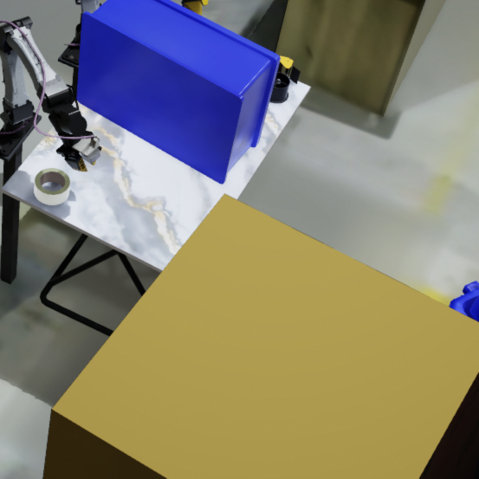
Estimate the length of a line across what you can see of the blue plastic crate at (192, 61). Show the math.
Physical size ≈ 62.5 cm
Opposite edges: (80, 33), (263, 126)
Size in the image = √((263 - 80)² + (126 - 33)²) = 205 px
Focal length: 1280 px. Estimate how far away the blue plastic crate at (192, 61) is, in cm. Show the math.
Distance = focal length · physical size / size in the image = 1280 · 62.5 / 205 = 390.2 cm
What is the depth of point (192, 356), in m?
2.426
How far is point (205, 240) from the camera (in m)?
2.589
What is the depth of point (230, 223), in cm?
262.2
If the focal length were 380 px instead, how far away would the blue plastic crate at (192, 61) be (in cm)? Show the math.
Distance = focal length · physical size / size in the image = 380 · 62.5 / 205 = 115.9 cm
